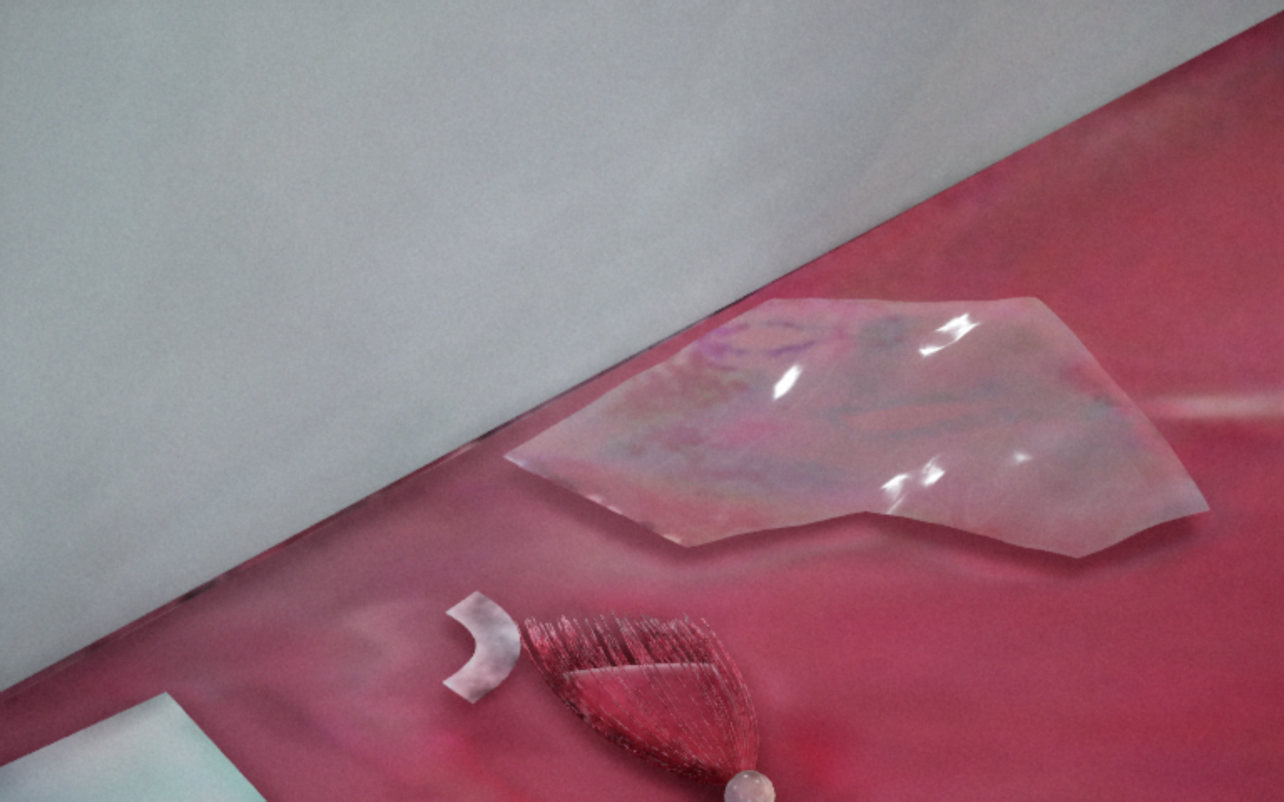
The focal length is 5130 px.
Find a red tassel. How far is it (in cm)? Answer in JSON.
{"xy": [694, 741], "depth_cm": 101.9}
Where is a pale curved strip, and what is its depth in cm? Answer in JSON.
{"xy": [482, 674], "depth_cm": 103.8}
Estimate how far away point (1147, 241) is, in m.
1.145
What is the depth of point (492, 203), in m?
1.056
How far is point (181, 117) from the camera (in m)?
0.987
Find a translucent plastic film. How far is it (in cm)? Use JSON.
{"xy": [841, 380], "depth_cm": 110.6}
